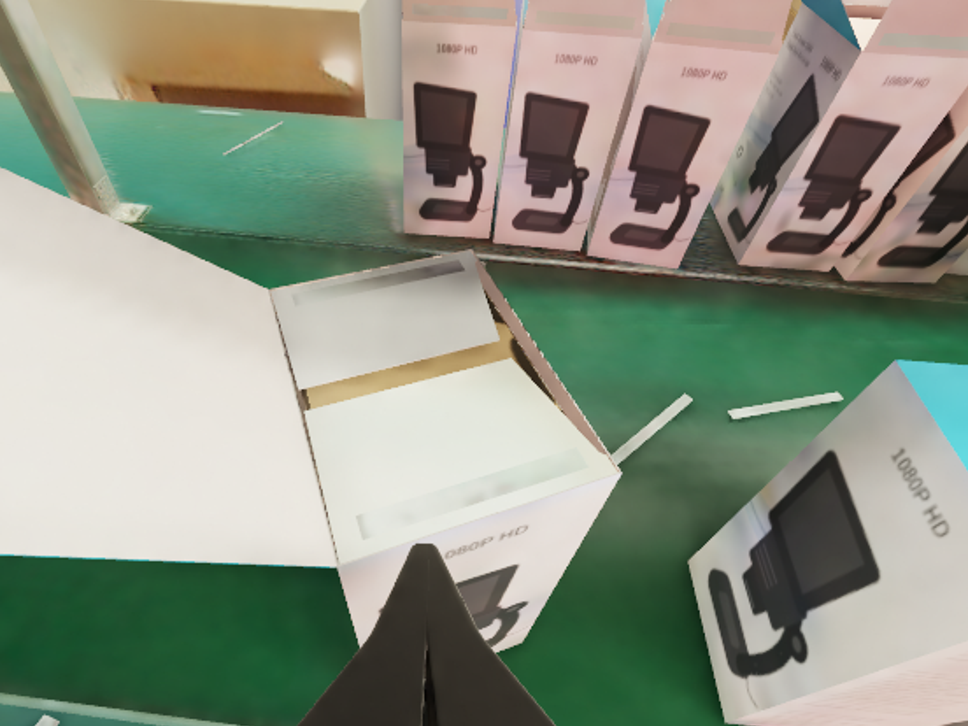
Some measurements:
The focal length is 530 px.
Does the box at (381,407) lie closer than 200 mm to the tips of the claw? Yes or no? Answer: Yes.
How far must the jaws travel forward to reach the level of the spot at pixel (149,313)? Answer: 101 mm.
In this picture, the spot at pixel (149,313) is left of the gripper or right? Answer: Left.
wrist camera vertical offset from the tool axis to the spot at pixel (149,313) Answer: Up: 21 mm.
